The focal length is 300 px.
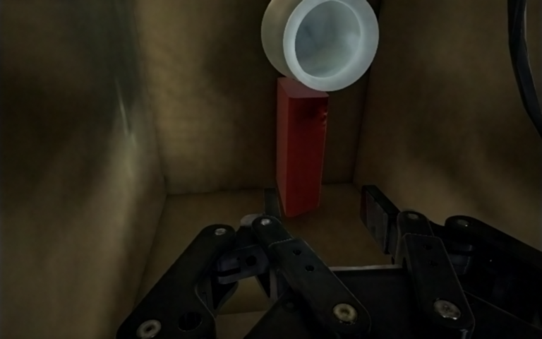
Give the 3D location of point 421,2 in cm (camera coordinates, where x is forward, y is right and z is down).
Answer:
(20.1, 10.1, -11.2)

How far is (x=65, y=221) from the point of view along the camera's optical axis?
0.124 meters

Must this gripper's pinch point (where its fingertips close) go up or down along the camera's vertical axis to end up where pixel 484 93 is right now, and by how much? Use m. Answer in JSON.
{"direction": "up", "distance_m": 0.057}

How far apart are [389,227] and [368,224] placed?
2.6 cm

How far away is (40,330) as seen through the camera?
0.345 feet

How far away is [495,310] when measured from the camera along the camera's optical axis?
3.19 inches

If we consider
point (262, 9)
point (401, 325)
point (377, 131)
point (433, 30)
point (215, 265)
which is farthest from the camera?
point (377, 131)

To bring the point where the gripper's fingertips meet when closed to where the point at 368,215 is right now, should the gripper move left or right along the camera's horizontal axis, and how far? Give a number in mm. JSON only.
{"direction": "right", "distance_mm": 25}

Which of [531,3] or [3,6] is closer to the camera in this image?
[3,6]

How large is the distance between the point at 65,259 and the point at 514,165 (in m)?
0.204

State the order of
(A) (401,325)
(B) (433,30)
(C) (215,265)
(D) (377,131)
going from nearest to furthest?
(A) (401,325)
(C) (215,265)
(B) (433,30)
(D) (377,131)

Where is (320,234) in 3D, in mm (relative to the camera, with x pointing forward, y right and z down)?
(262, 44, 57)

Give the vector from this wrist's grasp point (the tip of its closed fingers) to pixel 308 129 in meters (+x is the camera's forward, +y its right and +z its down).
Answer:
(0.050, 0.001, -0.048)

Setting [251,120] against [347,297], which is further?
[251,120]

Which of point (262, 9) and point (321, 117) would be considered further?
point (262, 9)

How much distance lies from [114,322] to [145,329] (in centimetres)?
11.9

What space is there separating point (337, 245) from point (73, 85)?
0.211 meters

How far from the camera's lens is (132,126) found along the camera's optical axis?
0.216 metres

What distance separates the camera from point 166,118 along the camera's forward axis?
10.98 inches

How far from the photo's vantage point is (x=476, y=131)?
16.2cm

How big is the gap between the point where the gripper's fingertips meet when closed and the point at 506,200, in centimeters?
9.2

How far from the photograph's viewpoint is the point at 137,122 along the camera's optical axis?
228 millimetres

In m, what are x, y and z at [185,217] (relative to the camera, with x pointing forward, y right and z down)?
(0.283, -0.080, 0.046)

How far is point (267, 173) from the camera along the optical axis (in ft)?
1.047

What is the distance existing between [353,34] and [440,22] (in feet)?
0.172

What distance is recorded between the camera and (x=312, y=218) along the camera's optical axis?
281 mm

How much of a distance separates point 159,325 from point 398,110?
0.223 m
